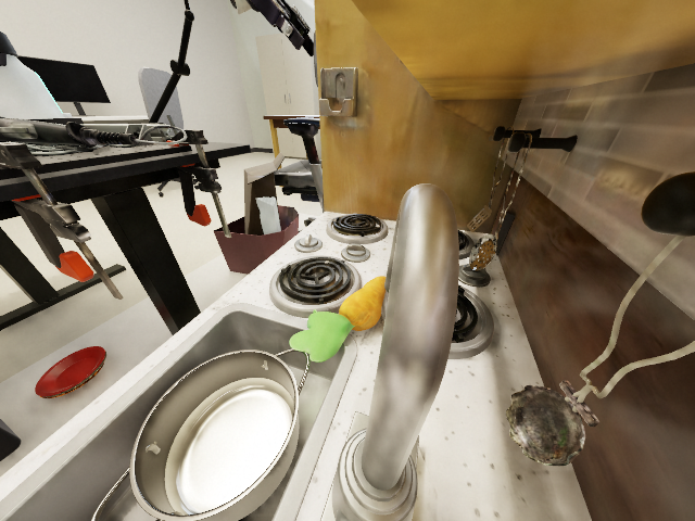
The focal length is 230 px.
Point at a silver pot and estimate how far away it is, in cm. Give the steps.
Position in the image: (182, 462)
Edge pixels: (151, 410), (281, 481)
Size in pixels = sqrt((281 - 151)**2 + (481 - 410)**2) = 148 px
Real size ~ 12.9 cm
Depth = focal length * real size / size in pixels = 230 * 12.9 / 148 = 20.0 cm
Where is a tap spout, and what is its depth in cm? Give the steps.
Position in the image: (397, 388)
Edge pixels: (382, 333), (451, 343)
Size in pixels = sqrt((451 - 382)**2 + (343 - 333)**2) = 70 px
Real size ~ 1.8 cm
Depth = focal length * real size / size in pixels = 230 * 1.8 / 70 = 5.9 cm
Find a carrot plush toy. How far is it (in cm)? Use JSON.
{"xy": [359, 310], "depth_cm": 25.2}
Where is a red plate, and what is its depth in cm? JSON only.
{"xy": [64, 368], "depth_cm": 81.4}
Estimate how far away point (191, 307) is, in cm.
66.1
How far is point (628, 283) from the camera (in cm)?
15.4
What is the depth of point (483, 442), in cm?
18.2
